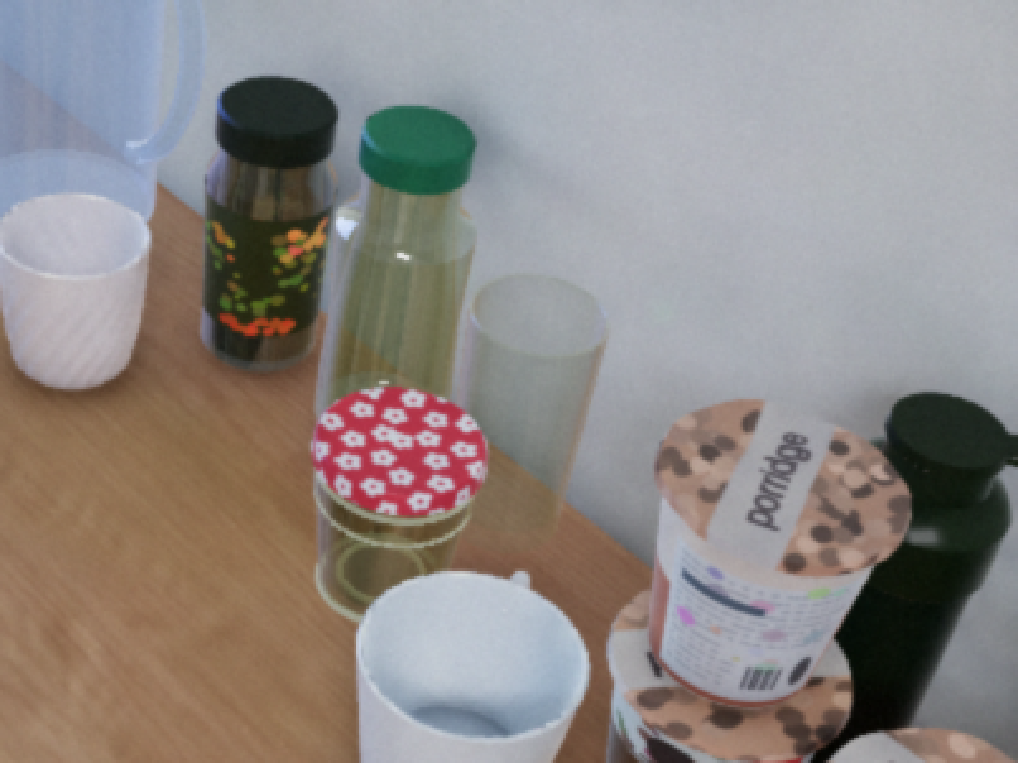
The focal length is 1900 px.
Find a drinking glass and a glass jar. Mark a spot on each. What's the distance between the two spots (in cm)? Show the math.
Drinking glass: pixel (531, 461), depth ≈ 92.4 cm
Glass jar: pixel (407, 435), depth ≈ 88.3 cm
Offset across the image ≈ 6.2 cm
Depth offset = 92.4 − 88.3 = 4.1 cm
Distance = √(offset across the image² + depth offset²) = √(6.2² + 4.1²) = 7.4 cm
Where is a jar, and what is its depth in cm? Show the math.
Pixel: (266, 213)
Edge pixels: (202, 256), (325, 268)
Apparent span = √((325 − 202)² + (268 − 256)²) = 124 px
Physical span ≈ 6.7 cm
Distance from the camera = focal length × physical span ÷ apparent span = 1900 × 6.7 ÷ 124 = 102.7 cm
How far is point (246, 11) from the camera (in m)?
1.07
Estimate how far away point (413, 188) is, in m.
0.91
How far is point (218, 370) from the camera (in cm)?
105.6
